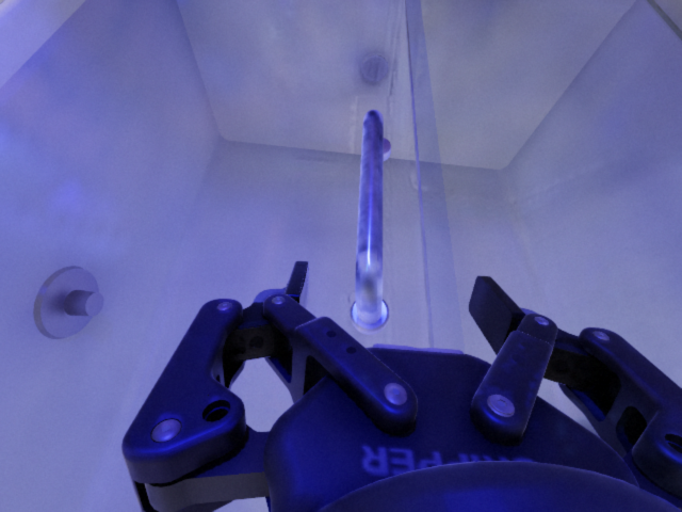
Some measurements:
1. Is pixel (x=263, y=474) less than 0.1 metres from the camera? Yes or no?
yes
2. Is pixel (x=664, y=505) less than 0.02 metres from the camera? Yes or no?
no
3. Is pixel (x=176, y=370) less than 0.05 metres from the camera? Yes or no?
no
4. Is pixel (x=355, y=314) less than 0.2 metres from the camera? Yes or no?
no
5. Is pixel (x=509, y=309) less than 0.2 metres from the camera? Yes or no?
yes
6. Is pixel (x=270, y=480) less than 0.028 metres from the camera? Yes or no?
no
